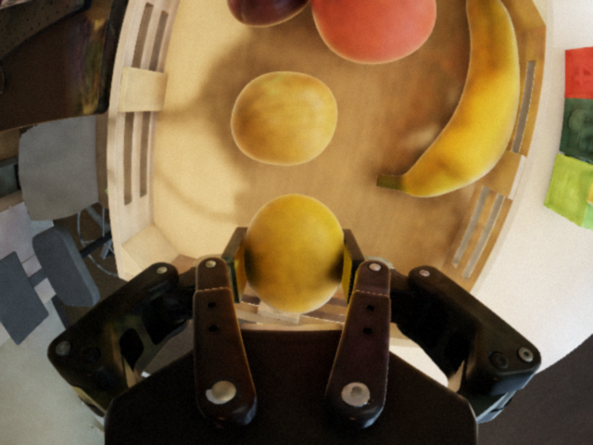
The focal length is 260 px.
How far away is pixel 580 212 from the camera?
0.127 metres

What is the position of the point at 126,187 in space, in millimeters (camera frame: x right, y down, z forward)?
(-131, -27, 171)

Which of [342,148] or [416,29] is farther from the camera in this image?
[342,148]

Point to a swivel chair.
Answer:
(26,314)

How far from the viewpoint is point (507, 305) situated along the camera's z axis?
0.725 feet

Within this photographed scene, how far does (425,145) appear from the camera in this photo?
168 millimetres

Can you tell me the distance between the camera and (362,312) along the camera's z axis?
64 mm

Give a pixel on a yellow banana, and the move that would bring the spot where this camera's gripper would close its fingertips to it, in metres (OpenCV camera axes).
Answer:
(435, 171), offset (0.089, -0.044, 0.006)

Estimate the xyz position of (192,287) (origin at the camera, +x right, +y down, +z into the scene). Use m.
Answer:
(-0.038, 0.024, 0.089)

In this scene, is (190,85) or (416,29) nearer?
(416,29)

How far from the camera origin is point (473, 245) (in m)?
0.165

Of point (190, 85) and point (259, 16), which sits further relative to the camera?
point (190, 85)

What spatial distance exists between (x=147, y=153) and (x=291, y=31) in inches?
5.60

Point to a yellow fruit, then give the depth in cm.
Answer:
(313, 247), 10.7 cm

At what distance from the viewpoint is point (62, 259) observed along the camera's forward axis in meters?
0.863

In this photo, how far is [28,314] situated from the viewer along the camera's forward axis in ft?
2.519

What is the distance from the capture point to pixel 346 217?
0.642 feet

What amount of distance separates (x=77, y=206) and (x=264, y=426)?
118.8cm

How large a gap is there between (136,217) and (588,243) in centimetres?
50.3

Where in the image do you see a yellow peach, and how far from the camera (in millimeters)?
[279, 136], 124 millimeters

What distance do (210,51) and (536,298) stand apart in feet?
1.397

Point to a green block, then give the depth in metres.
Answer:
(571, 177), 0.137 metres
